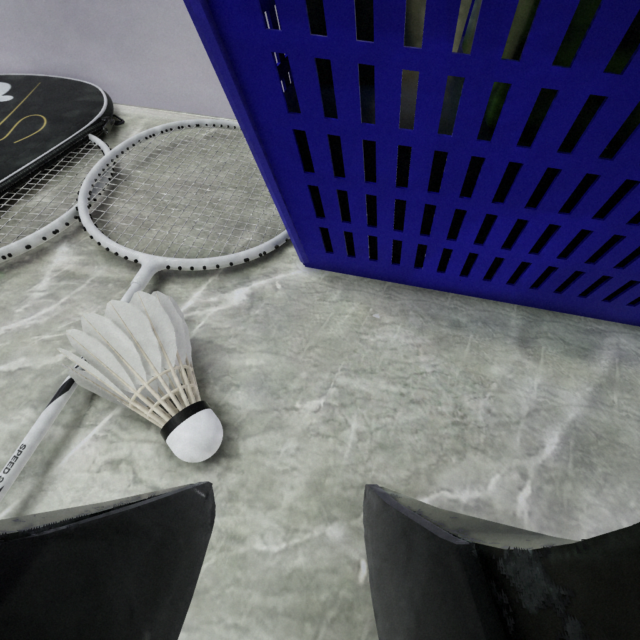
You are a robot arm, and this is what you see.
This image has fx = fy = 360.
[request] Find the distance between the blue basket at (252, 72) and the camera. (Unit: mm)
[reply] The blue basket at (252, 72) sits about 167 mm away.
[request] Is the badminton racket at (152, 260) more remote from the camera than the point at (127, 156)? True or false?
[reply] False.
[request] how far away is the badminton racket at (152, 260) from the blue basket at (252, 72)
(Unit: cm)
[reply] I get 14.9 cm.
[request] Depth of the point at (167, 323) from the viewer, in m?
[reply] Close to 0.192 m.
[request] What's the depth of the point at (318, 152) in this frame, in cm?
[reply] 19.7 cm, roughly.
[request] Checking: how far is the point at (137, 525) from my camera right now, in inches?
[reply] 2.4 in.
